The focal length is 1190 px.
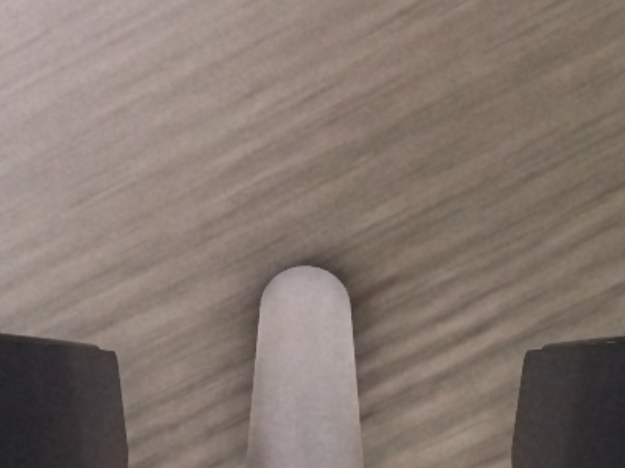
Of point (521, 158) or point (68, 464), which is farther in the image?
point (521, 158)

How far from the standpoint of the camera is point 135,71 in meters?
0.111

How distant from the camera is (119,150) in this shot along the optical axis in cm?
11.4

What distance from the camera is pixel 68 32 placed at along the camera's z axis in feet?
0.361

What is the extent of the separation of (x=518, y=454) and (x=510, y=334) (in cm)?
3.1

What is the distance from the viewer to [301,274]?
0.116m

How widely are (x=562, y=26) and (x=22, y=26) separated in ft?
0.165

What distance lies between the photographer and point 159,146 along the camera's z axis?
11.4 cm

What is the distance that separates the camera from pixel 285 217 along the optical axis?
11.7cm

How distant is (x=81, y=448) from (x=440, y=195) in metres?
0.052

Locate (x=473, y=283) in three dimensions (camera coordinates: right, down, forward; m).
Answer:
(0.016, 0.005, 0.119)

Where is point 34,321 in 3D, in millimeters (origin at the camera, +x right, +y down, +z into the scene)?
(-28, 9, 121)

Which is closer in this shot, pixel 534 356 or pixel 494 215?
pixel 534 356

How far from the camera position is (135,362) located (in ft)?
0.402

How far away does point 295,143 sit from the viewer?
11.4cm

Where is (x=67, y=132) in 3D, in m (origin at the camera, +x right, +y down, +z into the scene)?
(-0.024, -0.010, 0.113)

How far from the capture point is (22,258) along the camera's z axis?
118 millimetres

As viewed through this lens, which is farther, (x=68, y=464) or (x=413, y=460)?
(x=413, y=460)

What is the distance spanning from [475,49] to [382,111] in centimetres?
1.0
